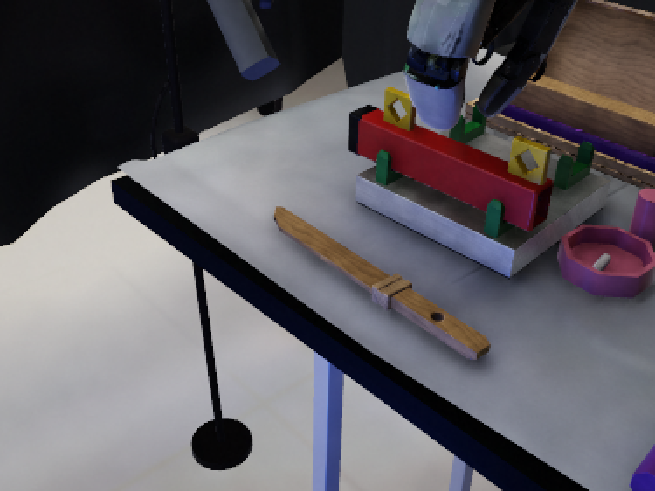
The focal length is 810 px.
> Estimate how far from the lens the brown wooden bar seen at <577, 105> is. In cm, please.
Around 64 cm.
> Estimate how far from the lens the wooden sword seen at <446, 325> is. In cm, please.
Around 45 cm.
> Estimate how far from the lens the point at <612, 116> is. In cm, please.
Around 62 cm.
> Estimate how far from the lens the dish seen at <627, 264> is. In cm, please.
Around 51 cm.
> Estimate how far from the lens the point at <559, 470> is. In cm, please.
Around 38 cm.
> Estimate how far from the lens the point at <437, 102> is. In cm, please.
Around 46 cm.
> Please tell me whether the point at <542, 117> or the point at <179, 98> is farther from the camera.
The point at <179, 98>.
